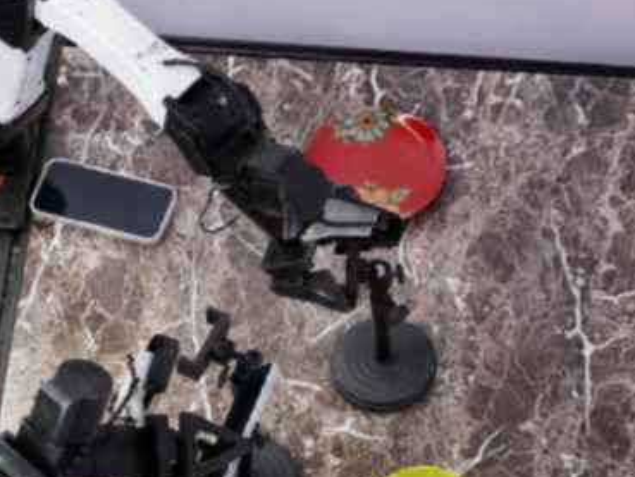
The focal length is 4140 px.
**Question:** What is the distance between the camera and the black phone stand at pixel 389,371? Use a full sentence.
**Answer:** The estimated depth of the black phone stand at pixel 389,371 from the camera is 439 cm.

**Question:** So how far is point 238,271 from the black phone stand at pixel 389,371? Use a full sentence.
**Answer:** Point 238,271 and the black phone stand at pixel 389,371 are 22 cm apart.

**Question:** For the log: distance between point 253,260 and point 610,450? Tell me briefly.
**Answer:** Point 253,260 and point 610,450 are 45 cm apart.

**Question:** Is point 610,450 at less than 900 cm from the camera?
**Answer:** Yes.

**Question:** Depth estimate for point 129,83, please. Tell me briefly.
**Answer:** Along the camera's viewing axis, point 129,83 is 414 cm out.

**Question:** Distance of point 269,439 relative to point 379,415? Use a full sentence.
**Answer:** Point 269,439 lies at a distance from point 379,415 of about 12 cm.

